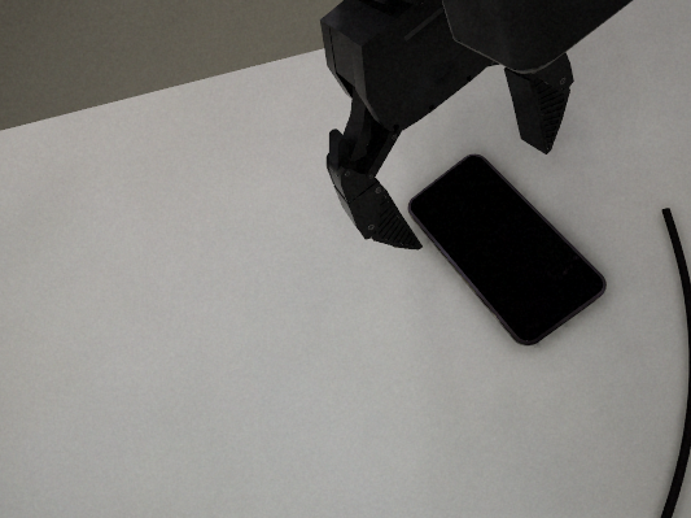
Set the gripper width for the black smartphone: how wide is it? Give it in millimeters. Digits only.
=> 78
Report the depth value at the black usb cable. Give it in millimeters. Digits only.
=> 316
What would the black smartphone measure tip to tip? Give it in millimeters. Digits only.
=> 152
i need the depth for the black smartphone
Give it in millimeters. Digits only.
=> 344
